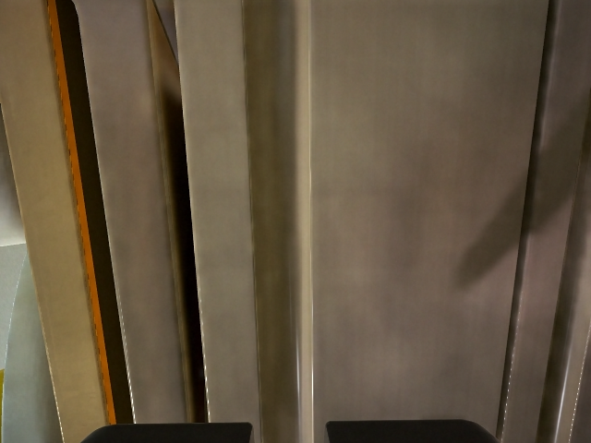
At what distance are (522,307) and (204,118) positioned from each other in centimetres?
16.0

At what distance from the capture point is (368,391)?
6.96 inches

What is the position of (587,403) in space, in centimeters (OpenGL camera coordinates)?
(15.1, -9.4, -21.2)

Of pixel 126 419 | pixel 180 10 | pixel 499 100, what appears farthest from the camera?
pixel 126 419

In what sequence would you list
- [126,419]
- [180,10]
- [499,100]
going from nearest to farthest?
1. [180,10]
2. [499,100]
3. [126,419]

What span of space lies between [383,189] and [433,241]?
1.26 inches

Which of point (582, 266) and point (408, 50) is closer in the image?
point (408, 50)

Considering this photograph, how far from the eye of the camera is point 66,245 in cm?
15.3

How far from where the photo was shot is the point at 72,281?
0.514 ft

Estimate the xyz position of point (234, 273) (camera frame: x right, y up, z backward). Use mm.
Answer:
(-23, -19, -150)

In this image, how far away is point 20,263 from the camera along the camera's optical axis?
0.699 meters

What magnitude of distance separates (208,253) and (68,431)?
0.335 ft

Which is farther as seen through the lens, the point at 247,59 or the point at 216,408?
the point at 216,408

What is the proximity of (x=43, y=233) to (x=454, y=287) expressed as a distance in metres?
0.164

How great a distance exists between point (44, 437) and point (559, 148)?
0.811 feet

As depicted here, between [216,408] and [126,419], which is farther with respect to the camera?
[126,419]

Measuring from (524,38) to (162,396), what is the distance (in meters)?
0.194

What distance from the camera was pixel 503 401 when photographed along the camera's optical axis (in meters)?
0.201

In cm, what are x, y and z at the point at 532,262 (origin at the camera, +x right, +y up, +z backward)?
(10.5, -1.8, -18.1)

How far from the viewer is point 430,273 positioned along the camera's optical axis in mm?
170

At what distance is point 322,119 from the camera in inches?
5.68

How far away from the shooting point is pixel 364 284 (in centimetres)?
16.4

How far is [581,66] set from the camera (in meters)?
0.164
